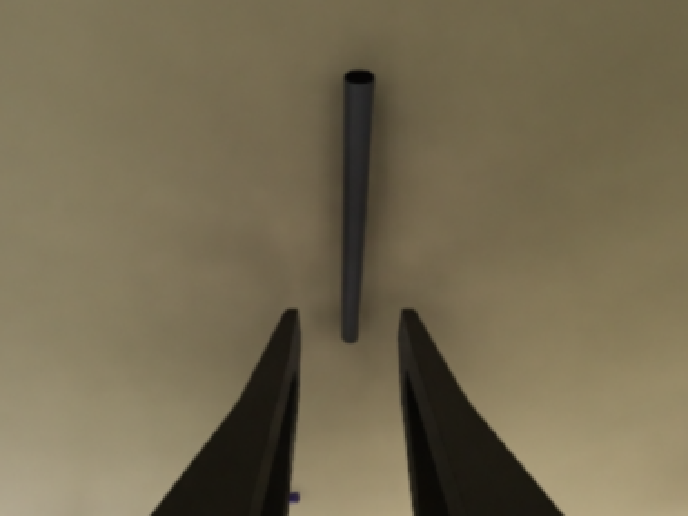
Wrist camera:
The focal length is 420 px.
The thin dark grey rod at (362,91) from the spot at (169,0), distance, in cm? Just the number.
3.3
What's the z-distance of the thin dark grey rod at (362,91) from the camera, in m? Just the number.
0.070
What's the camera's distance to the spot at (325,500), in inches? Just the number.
11.4
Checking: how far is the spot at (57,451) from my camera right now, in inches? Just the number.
8.7
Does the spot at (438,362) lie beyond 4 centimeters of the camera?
Yes.
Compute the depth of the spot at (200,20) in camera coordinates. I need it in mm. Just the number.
67
